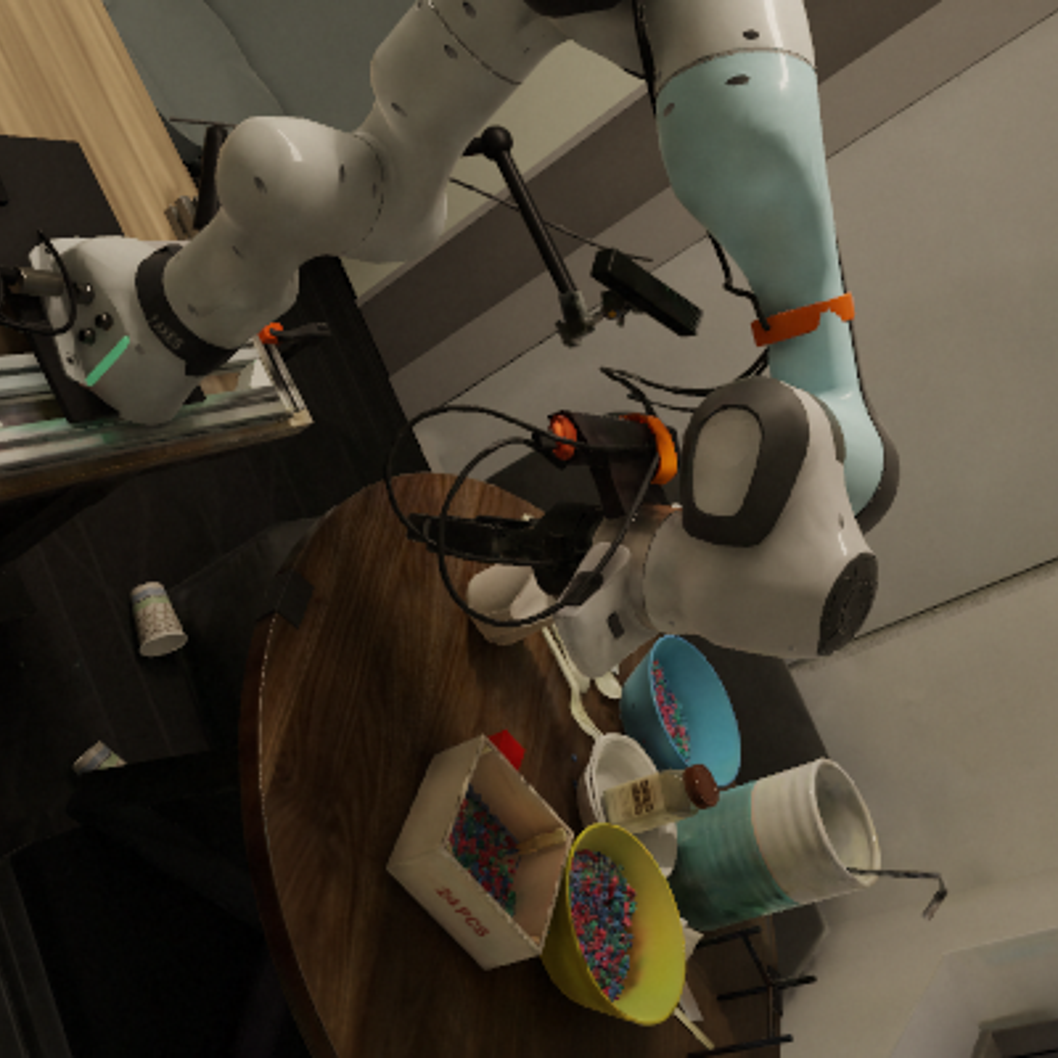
<question>The light wooden box at [546, 853] — how wide is it in reality? In m, please.</question>
<answer>0.16 m.</answer>
<question>Say which is more distant from the camera: the blue bowl at [694, 675] or the yellow bowl at [564, 961].</question>
<answer>The blue bowl.</answer>
<question>Seen from the camera, which is farther off, the paper cup at [167, 638] or the light wooden box at [546, 853]?</question>
<answer>The paper cup.</answer>
<question>depth from camera for the small spice jar at [622, 805]
In m, please.</question>
<answer>1.22 m.</answer>
